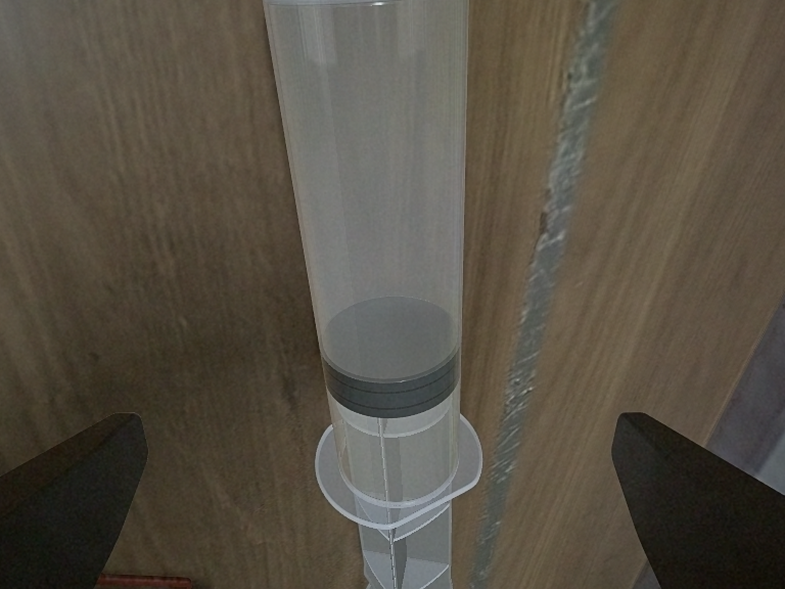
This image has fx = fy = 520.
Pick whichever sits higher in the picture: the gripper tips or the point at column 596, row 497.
the gripper tips

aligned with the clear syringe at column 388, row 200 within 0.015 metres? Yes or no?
no

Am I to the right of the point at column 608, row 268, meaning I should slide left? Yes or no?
no

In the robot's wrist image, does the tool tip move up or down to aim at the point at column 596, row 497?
down

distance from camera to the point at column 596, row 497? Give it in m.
0.401 metres

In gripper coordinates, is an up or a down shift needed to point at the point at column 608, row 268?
down

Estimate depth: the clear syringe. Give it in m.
0.123 metres

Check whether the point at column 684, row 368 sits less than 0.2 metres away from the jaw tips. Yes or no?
no

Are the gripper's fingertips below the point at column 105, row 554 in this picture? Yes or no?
no

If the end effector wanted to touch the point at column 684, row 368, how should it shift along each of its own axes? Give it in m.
right 0.206 metres / down 0.131 metres / forward 0.234 metres

